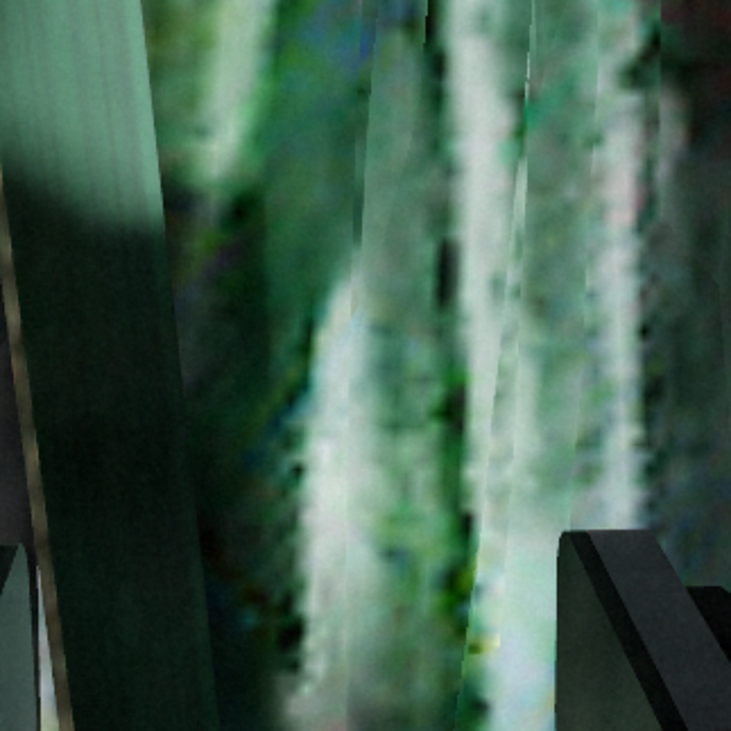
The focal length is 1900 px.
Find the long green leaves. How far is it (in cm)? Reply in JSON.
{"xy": [66, 7], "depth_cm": 22.8}
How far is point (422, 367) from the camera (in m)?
0.255
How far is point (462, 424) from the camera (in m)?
0.257
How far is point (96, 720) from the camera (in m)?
0.249
